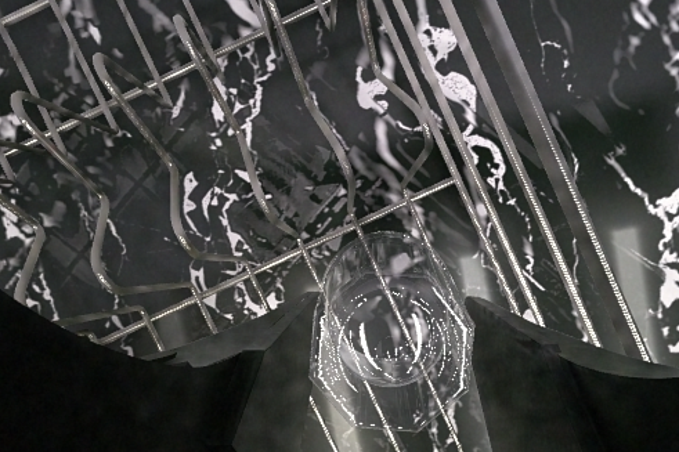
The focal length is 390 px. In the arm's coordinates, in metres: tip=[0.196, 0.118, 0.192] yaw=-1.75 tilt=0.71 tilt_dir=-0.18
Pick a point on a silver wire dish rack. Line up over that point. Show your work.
Silver wire dish rack: at (18, 96)
Spot straight below the gripper: (388, 259)
Error right in the picture ≈ -0.126 m
Error up in the picture ≈ 0.067 m
Picture right, in the arm's axes = (cos(yaw), sin(yaw)) = (cos(-1.75), sin(-1.75)) = (-0.178, -0.984)
Picture up, in the arm's axes = (-sin(yaw), cos(yaw)) = (0.984, -0.178)
Move = error right · picture right + error up · picture up = -0.126 · (-0.178, -0.984) + 0.067 · (0.984, -0.178) = (0.088, 0.112) m
Goal = tip + move = (0.196, 0.118) + (0.088, 0.112) = (0.284, 0.230) m
Length of the move = √(0.088² + 0.112²) = 0.142 m
Lined up already (within 0.02 m)? 0.142 ≥ 0.02, so no
